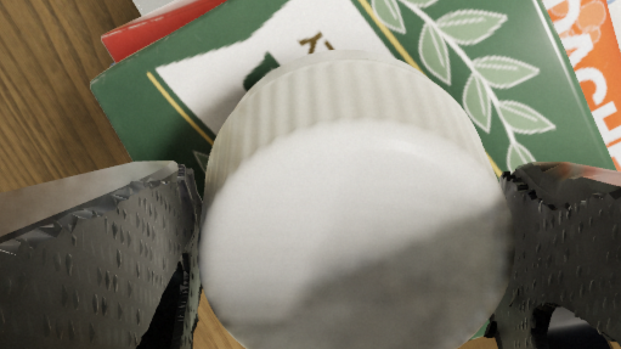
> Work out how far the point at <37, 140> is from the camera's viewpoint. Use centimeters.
Around 35.6 cm.
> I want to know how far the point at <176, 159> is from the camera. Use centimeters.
Around 9.4 cm.
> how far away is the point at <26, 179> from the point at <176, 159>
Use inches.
Around 12.2 in.
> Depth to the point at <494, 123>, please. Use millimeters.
Around 85 mm.
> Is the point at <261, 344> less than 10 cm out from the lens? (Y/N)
Y.
